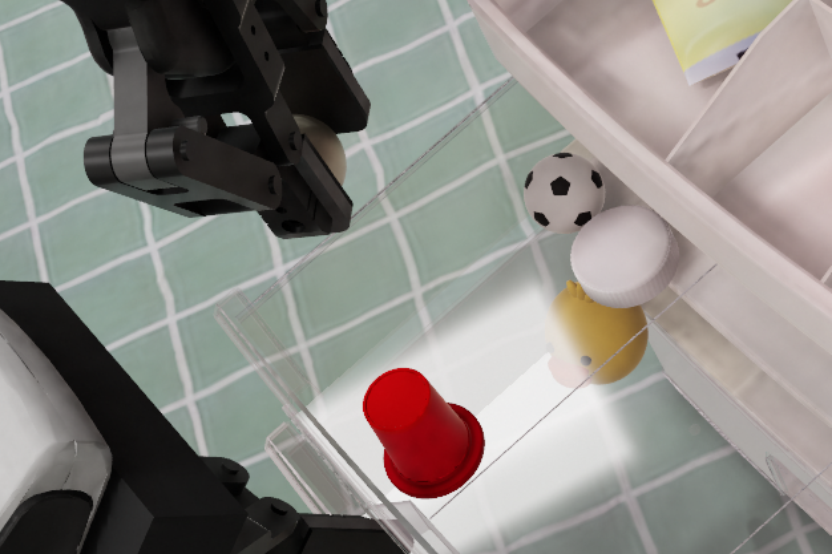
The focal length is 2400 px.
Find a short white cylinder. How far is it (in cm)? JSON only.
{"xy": [630, 243], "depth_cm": 69.9}
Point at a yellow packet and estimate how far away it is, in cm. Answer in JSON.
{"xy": [710, 8], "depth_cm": 66.1}
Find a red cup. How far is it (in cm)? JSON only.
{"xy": [440, 445], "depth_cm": 67.6}
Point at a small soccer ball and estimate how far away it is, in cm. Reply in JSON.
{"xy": [564, 186], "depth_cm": 70.4}
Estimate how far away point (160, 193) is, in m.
0.587
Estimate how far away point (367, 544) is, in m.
0.664
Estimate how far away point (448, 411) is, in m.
0.678
